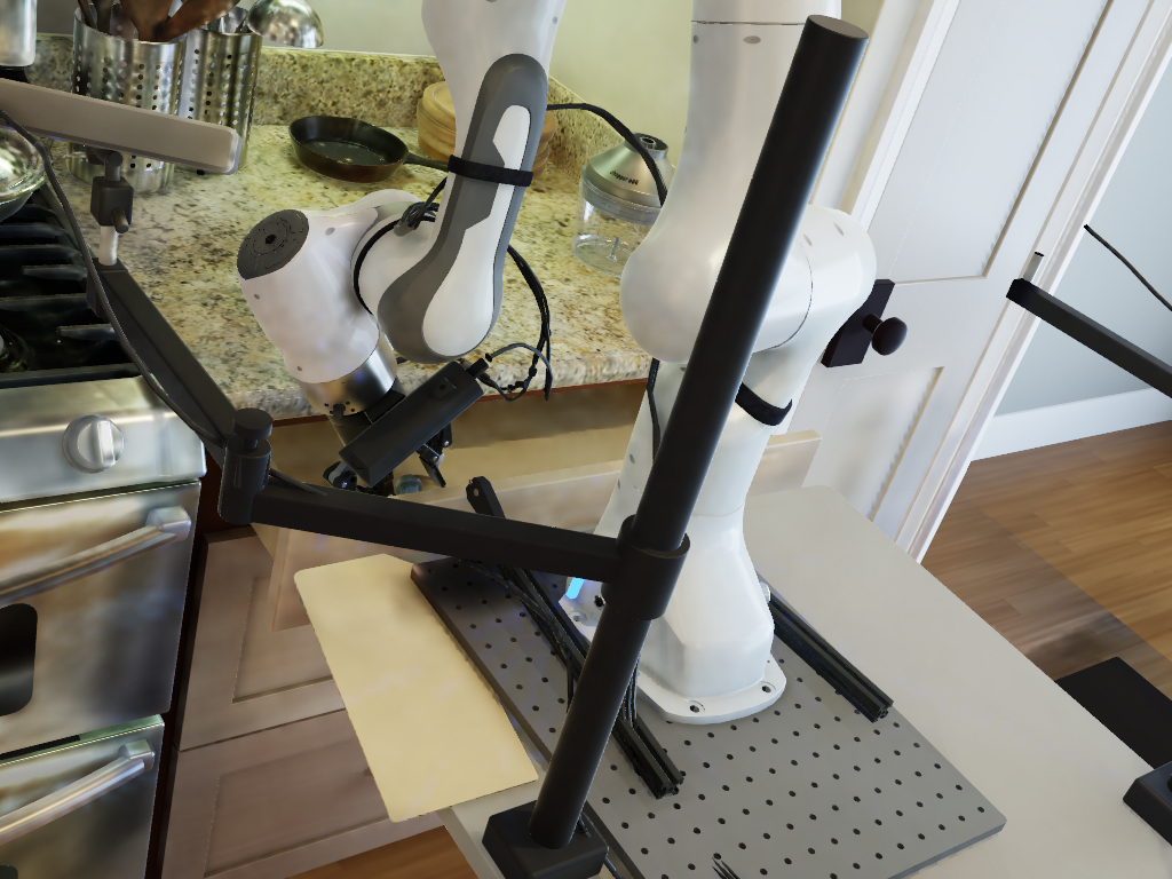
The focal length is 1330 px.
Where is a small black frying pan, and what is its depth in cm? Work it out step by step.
Pixel: (314, 149)
Opposite edges: (292, 143), (436, 159)
Size in the image = √((436 − 292)² + (159 − 143)²) = 145 px
True size ≈ 19.0 cm
Depth = focal length × true size / size in the image = 1330 × 19.0 / 145 = 174.3 cm
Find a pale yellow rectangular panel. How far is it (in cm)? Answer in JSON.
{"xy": [404, 671], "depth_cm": 107.9}
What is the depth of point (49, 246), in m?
1.325
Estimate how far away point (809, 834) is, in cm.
102.5
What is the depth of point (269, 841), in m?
1.693
